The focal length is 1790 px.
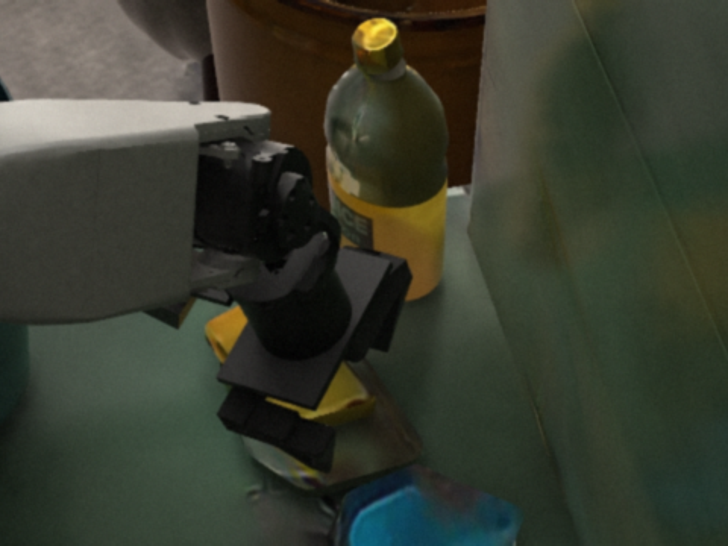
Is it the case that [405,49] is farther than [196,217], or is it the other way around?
[405,49]

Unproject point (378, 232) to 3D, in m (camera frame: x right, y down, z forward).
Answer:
(0.010, -0.029, 1.294)

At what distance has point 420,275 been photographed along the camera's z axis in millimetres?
1345

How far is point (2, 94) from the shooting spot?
45.36 inches

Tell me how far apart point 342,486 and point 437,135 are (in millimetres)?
259

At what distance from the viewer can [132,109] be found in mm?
894

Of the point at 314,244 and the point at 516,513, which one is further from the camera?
the point at 516,513

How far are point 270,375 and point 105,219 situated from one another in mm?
198

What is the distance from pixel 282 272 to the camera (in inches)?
38.06

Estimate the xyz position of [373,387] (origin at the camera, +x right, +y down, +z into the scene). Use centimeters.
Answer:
(0.7, 8.4, 131.6)

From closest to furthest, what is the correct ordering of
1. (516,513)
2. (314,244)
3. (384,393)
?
(314,244) → (516,513) → (384,393)

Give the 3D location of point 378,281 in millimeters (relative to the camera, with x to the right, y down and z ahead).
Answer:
(8, 5, 1029)

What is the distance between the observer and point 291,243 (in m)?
0.922

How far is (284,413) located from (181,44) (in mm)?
1128

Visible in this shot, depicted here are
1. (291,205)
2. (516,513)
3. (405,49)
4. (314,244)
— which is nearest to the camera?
(291,205)

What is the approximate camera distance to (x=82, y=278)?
2.781ft

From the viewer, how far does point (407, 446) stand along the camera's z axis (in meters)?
1.286

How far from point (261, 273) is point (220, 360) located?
360 mm

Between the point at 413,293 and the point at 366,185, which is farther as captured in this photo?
the point at 413,293

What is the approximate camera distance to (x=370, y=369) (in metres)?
1.325

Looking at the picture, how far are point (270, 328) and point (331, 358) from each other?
0.138ft

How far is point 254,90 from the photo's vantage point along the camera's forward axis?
5.755 feet

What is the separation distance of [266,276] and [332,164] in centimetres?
31.8
